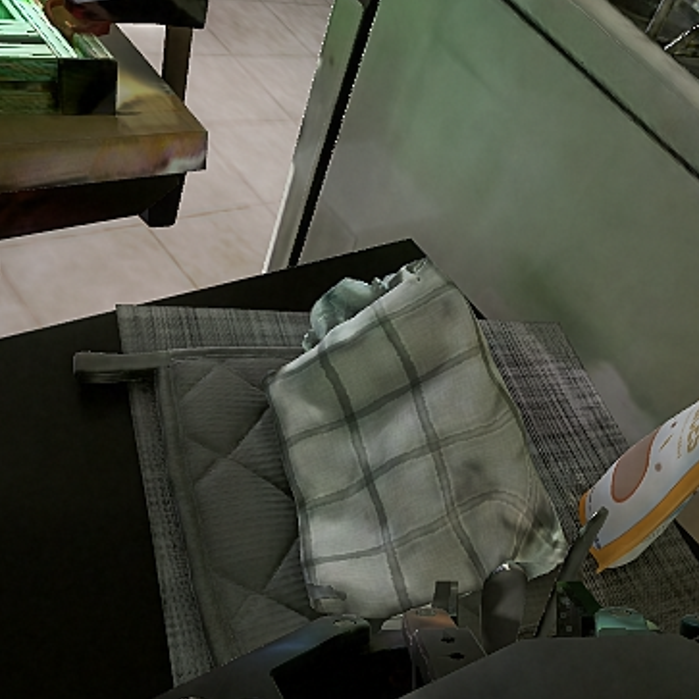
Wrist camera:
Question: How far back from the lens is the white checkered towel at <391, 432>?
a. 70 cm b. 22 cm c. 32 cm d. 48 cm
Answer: c. 32 cm

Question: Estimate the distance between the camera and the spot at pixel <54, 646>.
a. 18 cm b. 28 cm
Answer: b. 28 cm

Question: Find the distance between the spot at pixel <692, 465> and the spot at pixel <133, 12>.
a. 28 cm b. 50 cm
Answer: b. 50 cm

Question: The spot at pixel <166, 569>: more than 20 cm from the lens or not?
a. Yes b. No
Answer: a. Yes

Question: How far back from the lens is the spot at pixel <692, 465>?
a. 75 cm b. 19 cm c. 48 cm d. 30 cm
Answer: d. 30 cm

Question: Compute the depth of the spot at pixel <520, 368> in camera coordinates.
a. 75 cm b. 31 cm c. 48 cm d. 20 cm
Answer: c. 48 cm

